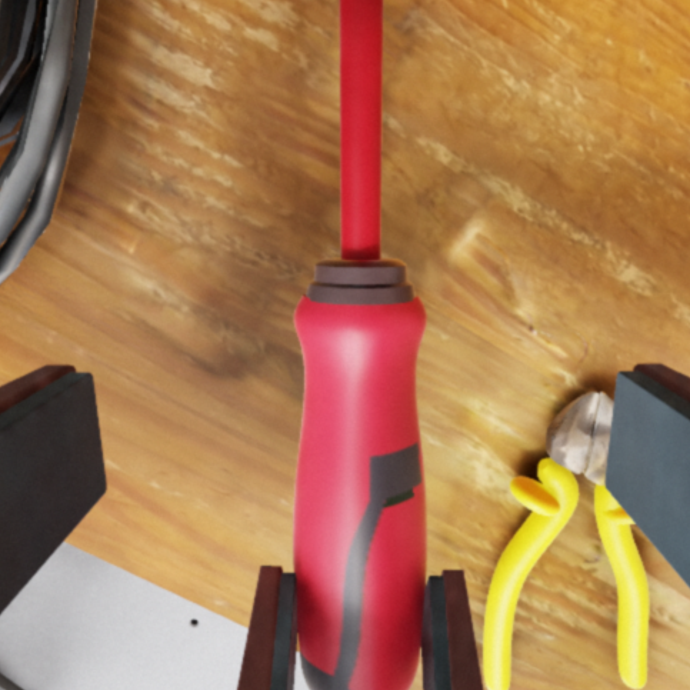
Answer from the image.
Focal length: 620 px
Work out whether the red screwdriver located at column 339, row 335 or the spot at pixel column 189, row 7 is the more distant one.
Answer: The spot at pixel column 189, row 7
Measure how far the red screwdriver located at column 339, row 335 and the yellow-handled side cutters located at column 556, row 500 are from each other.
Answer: Around 196 mm
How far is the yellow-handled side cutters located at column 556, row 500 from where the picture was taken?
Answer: Around 269 mm
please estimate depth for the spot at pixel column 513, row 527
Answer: Around 293 mm
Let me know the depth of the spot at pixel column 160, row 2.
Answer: Around 244 mm
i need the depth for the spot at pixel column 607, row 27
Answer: Around 242 mm
